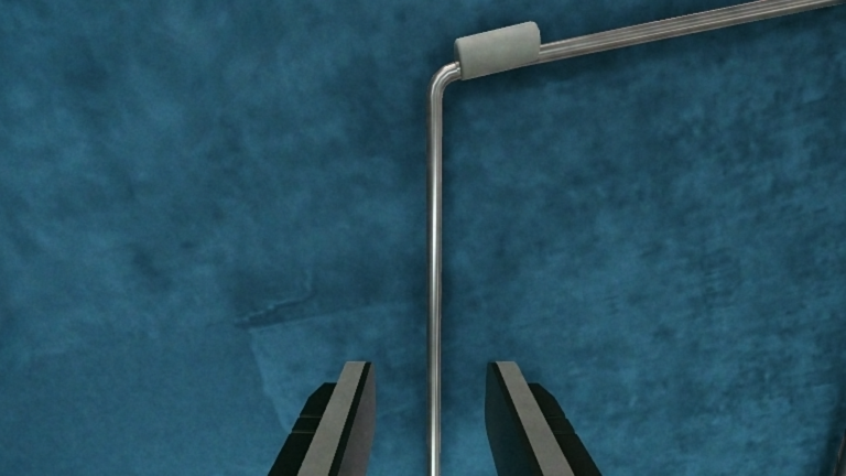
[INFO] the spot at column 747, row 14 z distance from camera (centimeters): 7.8
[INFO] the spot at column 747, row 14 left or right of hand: right
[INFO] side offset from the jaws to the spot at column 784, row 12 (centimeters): 9.2 to the right
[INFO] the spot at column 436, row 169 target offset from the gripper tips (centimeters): 0.2 to the right, then 6.0 up, then 1.9 forward
